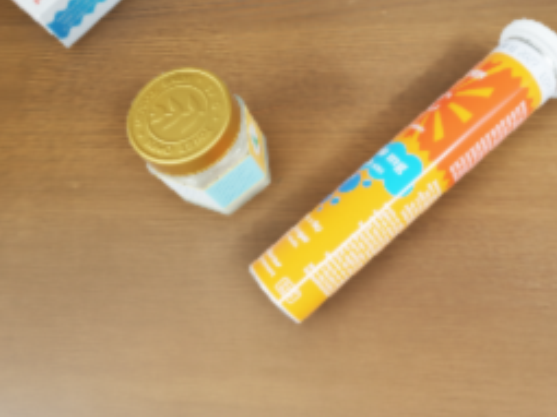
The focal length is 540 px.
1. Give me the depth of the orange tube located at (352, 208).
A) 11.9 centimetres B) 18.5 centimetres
B)
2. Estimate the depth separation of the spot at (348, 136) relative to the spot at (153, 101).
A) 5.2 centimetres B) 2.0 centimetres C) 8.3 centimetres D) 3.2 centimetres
D)
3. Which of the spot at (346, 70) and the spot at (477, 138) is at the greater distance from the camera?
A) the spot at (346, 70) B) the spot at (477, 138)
A)
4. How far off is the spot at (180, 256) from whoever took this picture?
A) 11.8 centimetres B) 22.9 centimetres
B)
